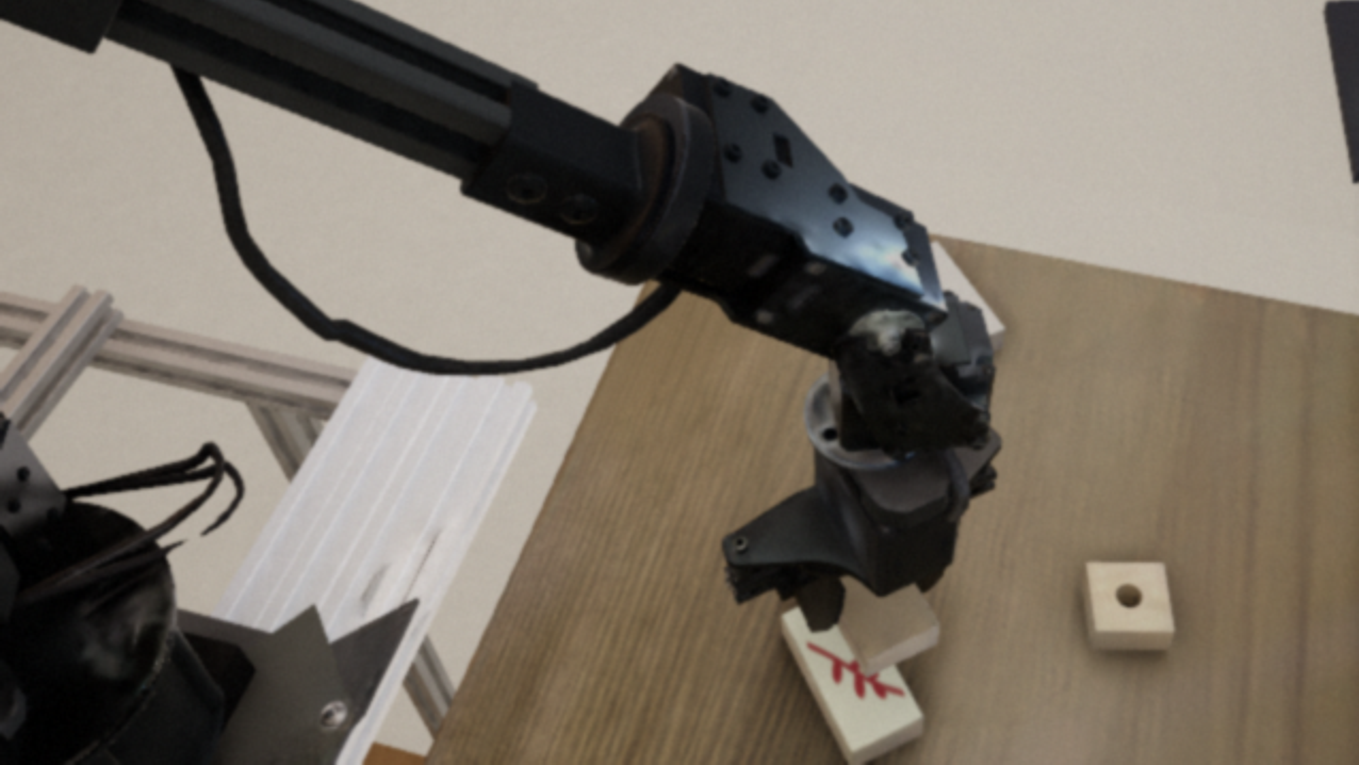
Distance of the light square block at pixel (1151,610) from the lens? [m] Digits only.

0.526

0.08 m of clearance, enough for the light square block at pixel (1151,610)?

Yep

